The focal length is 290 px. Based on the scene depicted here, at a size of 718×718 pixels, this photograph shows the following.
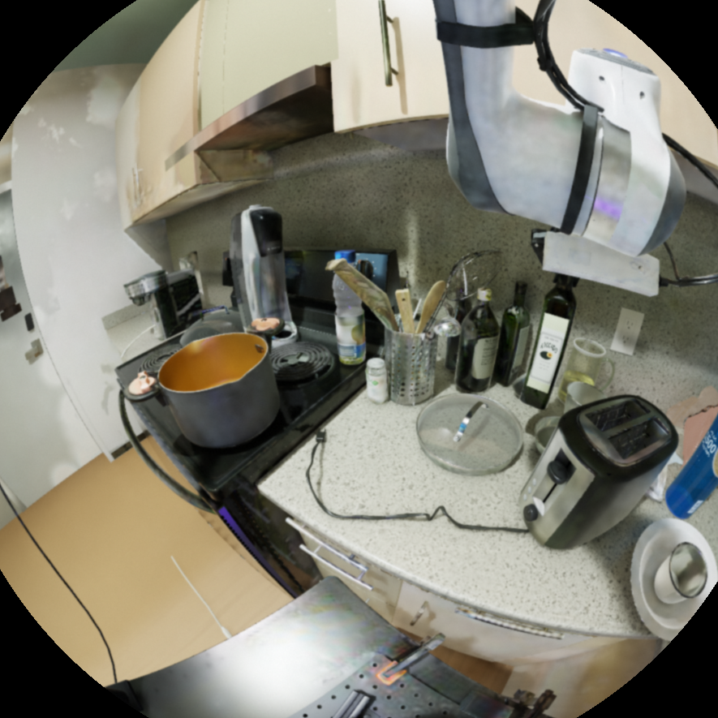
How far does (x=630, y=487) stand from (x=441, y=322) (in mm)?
432

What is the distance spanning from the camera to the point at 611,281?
0.649 ft

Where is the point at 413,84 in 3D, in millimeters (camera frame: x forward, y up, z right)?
(309, 436, 85)

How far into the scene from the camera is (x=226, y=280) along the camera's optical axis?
1.09m

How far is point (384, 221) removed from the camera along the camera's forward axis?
75.2 cm

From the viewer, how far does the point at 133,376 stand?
2.443ft

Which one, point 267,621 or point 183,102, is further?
point 183,102

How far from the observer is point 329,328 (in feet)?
2.92

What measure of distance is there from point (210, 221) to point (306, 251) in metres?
0.79

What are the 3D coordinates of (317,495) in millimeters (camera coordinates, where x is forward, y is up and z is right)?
(462, -236, -72)

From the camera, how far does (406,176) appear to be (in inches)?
25.80

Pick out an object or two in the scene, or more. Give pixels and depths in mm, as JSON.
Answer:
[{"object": "cooking pot", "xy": [219, 406], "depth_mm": 425}, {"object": "wooden spatula", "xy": [340, 266], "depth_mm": 447}, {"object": "toaster", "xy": [582, 461], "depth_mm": 257}, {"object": "coffee maker", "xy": [165, 311], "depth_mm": 1085}, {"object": "glass container", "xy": [579, 362], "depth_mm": 541}, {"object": "dark glass bottle", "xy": [475, 350], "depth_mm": 629}]

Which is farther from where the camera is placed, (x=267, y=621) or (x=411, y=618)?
(x=411, y=618)

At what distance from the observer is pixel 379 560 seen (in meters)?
0.35

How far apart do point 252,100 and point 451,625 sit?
51.26 inches

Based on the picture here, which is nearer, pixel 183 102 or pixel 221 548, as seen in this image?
pixel 183 102

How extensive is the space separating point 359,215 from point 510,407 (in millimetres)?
671

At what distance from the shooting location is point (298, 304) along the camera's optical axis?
0.95m
